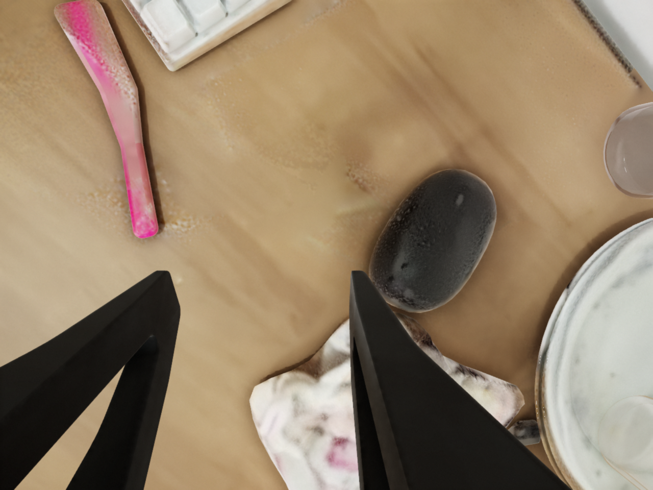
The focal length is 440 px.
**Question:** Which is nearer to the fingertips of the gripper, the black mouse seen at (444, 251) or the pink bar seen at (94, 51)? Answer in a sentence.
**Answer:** Checking the black mouse seen at (444, 251) against the pink bar seen at (94, 51), the one nearer my gripper is the black mouse.

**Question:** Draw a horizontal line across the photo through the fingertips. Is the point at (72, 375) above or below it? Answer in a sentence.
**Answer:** In the photo, the point at (72, 375) is below the fingertips.

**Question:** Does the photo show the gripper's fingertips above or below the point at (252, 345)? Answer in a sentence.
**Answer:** The gripper's fingertips appear above the point at (252, 345) in the photo.

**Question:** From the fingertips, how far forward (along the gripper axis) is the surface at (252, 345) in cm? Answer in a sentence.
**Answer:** Only counting the approach direction, the surface at (252, 345) is forward of the fingertip plane by 10.0 cm.

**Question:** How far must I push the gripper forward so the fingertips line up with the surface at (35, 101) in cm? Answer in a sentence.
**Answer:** The axial distance from the jaws to the surface at (35, 101) is 16.3 cm.

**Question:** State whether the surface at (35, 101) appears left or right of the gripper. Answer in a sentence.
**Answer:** Horizontally, the surface at (35, 101) is offset from the gripper to the left.

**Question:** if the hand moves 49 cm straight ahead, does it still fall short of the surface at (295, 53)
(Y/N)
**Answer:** N.

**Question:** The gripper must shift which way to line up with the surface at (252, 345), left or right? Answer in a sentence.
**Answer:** Relative to my fingers, the surface at (252, 345) is on my left.

